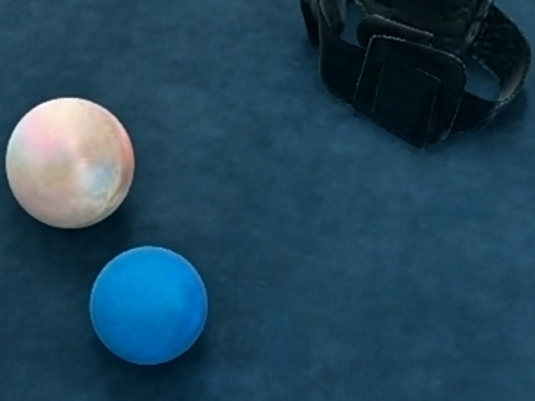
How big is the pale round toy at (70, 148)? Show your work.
True span ~ 6.2 cm
Endpoints: (70, 98), (70, 227)
Span in pixels = 227 - 98 = 129 px
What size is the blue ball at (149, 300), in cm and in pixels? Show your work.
True span ~ 4.8 cm
Endpoints: (149, 247), (149, 364)
Span in pixels = 364 - 247 = 117 px
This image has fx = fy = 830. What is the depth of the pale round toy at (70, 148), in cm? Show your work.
Distance from the camera = focal length * true span / span in pixels = 830 * 6.2 / 129 = 39.9 cm
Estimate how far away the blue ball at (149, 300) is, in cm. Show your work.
Distance from the camera = focal length * true span / span in pixels = 830 * 4.8 / 117 = 34.1 cm
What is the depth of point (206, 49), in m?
0.538
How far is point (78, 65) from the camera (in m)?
0.515
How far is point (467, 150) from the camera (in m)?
0.486
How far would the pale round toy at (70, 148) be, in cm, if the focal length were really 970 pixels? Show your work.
Distance from the camera = focal length * true span / span in pixels = 970 * 6.2 / 129 = 46.6 cm
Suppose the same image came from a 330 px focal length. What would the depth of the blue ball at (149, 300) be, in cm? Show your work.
Distance from the camera = focal length * true span / span in pixels = 330 * 4.8 / 117 = 13.5 cm
